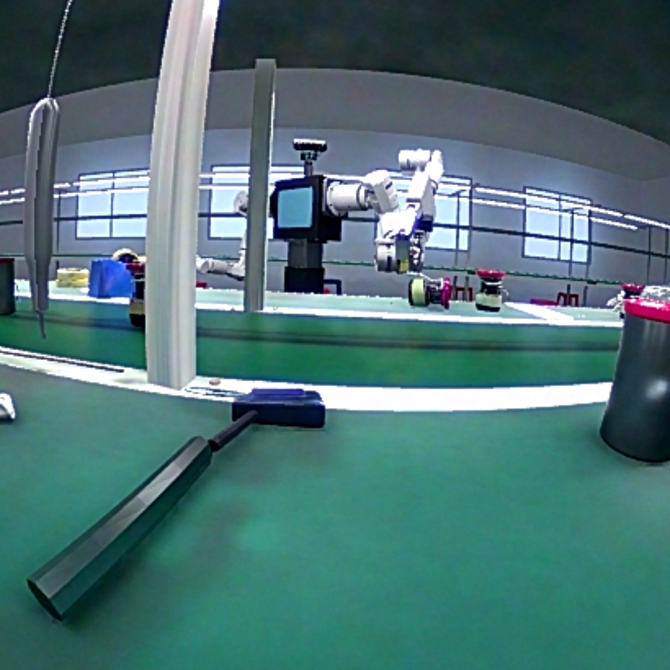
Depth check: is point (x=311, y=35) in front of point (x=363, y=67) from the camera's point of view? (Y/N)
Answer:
Y.
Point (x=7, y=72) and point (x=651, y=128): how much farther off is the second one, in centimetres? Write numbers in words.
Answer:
Twenty-two centimetres.
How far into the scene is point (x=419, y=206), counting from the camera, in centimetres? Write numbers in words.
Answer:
Eighty-eight centimetres.
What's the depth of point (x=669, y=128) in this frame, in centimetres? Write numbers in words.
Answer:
Sixty-one centimetres.
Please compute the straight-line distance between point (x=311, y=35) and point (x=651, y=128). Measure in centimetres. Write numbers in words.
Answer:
Ninety-two centimetres.
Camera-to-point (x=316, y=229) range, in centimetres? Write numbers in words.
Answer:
One hundred fifty-four centimetres.
